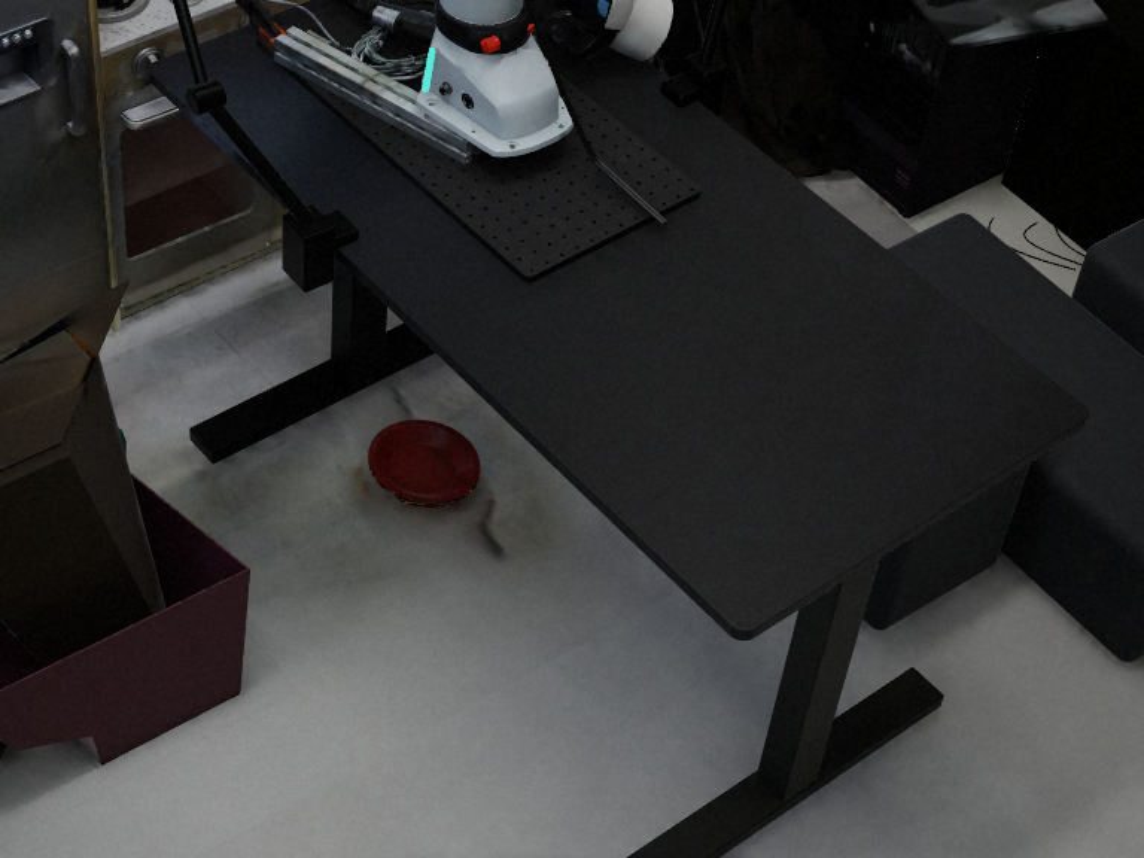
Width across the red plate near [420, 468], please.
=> About 0.17 m.
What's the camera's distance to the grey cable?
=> About 3.20 m.
